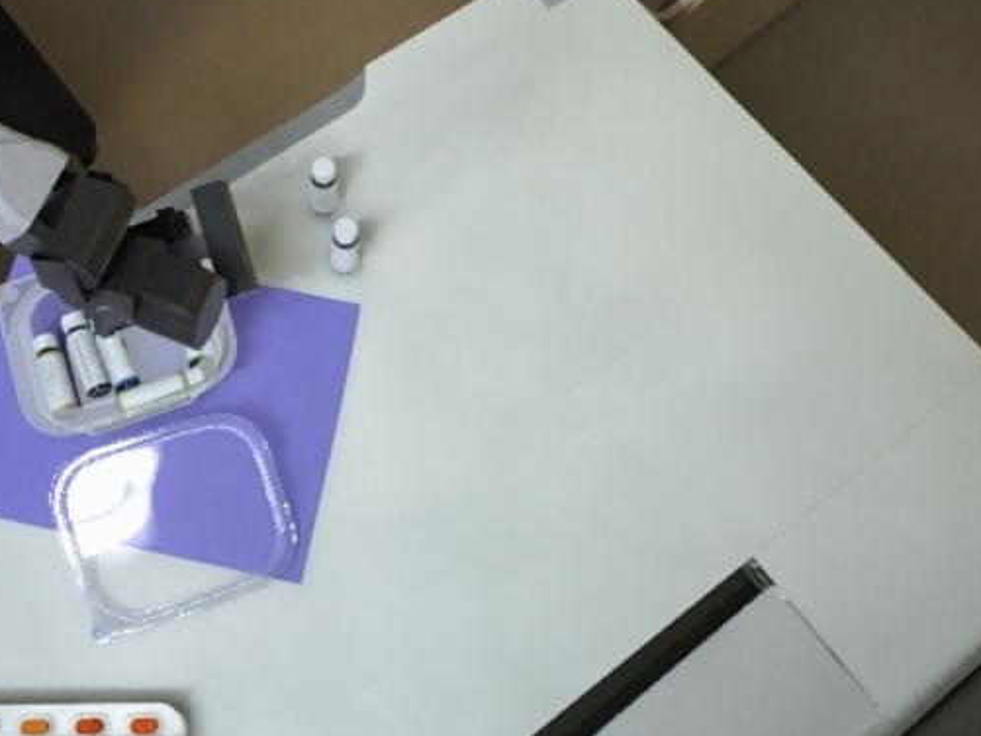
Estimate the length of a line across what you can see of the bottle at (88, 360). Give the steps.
True size ≈ 8.1 cm
Edges: (70, 313), (102, 397)
Size in pixels = √((102 − 70)² + (397 − 313)²) = 90 px
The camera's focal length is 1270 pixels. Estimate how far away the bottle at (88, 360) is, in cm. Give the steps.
Distance from the camera = focal length × true size ÷ size in pixels = 1270 × 8.1 ÷ 90 = 114.3 cm
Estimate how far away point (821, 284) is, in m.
1.209
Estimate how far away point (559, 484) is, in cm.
111.7
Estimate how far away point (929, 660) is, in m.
1.061
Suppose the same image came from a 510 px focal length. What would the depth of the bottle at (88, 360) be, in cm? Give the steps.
Distance from the camera = focal length × true size ÷ size in pixels = 510 × 8.1 ÷ 90 = 45.9 cm
